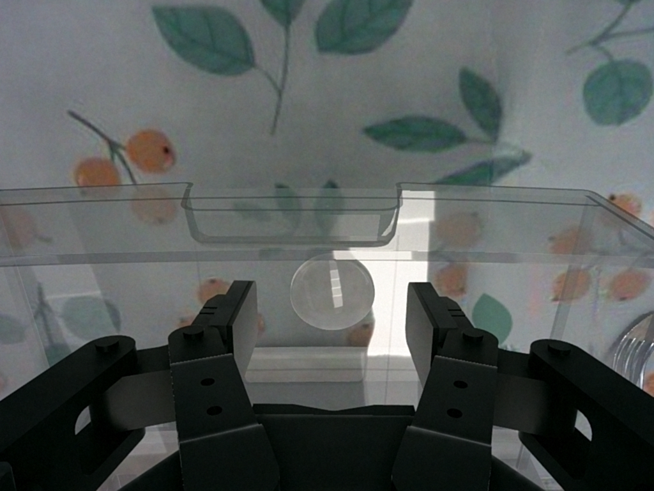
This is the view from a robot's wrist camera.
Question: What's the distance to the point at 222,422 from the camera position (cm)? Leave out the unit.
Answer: 7.4

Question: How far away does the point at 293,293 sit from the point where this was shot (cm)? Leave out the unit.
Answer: 16.8

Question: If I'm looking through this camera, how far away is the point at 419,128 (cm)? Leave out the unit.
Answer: 22.0

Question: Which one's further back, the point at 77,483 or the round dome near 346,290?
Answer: round dome near 346,290

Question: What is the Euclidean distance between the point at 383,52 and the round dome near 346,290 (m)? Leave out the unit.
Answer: 0.110

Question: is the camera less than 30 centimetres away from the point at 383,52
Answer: Yes

